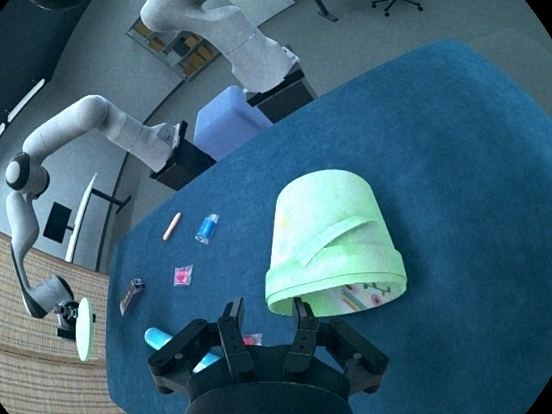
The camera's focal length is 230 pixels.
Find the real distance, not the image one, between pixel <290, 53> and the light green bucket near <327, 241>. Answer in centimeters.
60.2
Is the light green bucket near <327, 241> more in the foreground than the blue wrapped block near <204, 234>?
yep
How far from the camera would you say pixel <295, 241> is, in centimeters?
19.3
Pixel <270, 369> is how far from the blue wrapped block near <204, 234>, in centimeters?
39.6
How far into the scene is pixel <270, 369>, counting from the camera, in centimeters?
9.9
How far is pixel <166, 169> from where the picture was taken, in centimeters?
77.0
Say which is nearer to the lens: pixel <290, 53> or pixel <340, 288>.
pixel <340, 288>
